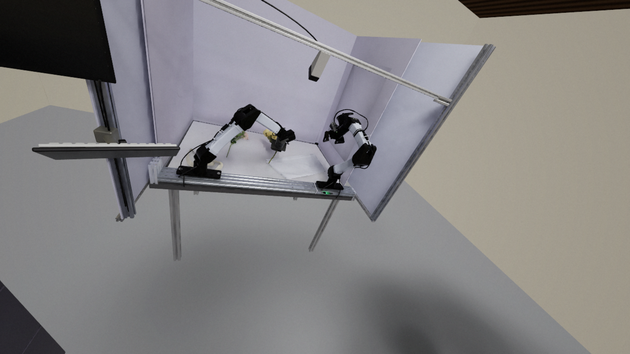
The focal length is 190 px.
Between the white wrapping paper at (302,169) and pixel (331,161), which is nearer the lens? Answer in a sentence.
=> Between pixel (331,161) and the white wrapping paper at (302,169), the one more in the foreground is the white wrapping paper at (302,169).
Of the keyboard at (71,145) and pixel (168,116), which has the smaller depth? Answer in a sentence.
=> Looking at the keyboard at (71,145) and pixel (168,116), the camera sits closer to the keyboard at (71,145).
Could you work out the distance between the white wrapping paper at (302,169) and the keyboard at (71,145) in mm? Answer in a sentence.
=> The white wrapping paper at (302,169) and the keyboard at (71,145) sit about 1126 mm from each other.
